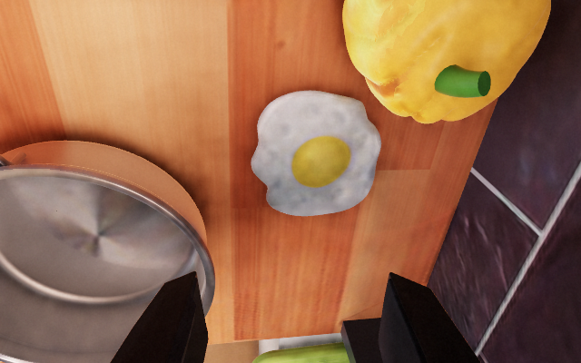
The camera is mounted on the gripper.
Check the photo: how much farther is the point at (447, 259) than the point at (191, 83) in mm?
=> 60
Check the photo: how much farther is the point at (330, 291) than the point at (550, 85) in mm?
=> 74
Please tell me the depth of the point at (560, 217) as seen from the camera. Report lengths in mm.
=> 125
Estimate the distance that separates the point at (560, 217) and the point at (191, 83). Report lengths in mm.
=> 133
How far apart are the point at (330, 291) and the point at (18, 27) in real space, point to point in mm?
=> 173
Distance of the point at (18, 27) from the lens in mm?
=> 113
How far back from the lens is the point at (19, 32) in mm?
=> 114
